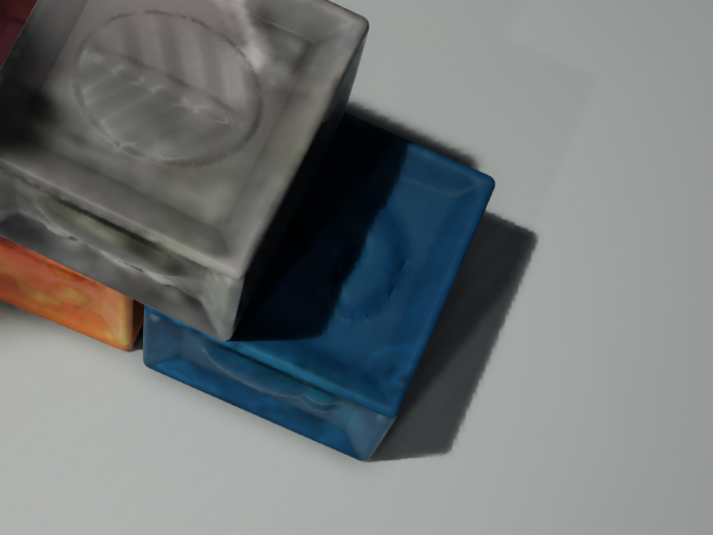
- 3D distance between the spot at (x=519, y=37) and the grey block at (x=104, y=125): 15cm
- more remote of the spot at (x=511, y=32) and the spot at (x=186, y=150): the spot at (x=511, y=32)
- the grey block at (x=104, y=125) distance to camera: 37cm
